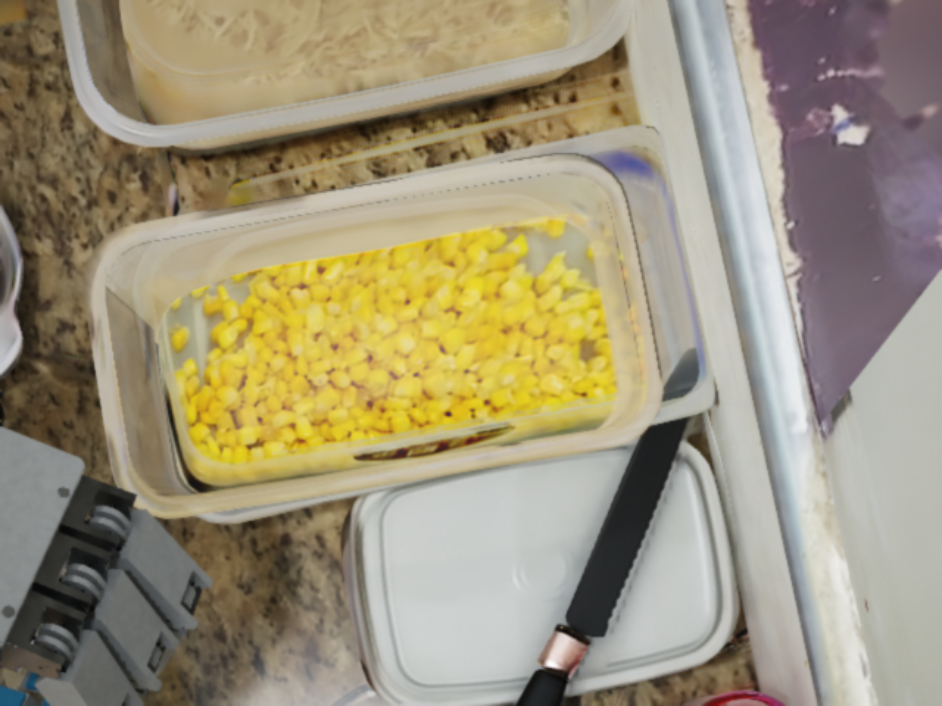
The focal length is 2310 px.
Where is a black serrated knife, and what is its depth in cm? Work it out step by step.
Position in the image: (604, 567)
Edges: (590, 553), (634, 573)
Size in the image = sqrt((634 - 590)^2 + (573 - 553)^2) = 48 px
True size: about 2.6 cm
Depth = focal length * true size / size in the image = 2310 * 2.6 / 48 = 125.1 cm
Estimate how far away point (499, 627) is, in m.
1.278
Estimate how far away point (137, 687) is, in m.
1.056
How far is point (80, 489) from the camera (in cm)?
102.5
